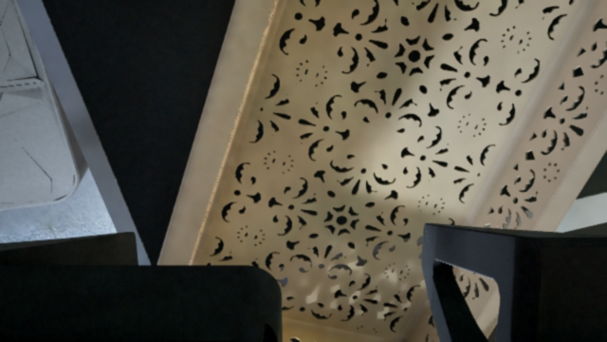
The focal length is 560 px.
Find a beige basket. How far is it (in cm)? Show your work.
Position in the image: (193, 239)
Edge pixels: (185, 170), (593, 170)
Span in pixels = 593 − 185 = 408 px
Actual span ≈ 20.3 cm
Distance = focal length × actual span ÷ span in pixels = 560 × 20.3 ÷ 408 = 27.9 cm
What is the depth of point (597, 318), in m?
0.100
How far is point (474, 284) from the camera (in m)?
0.331
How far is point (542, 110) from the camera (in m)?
0.308
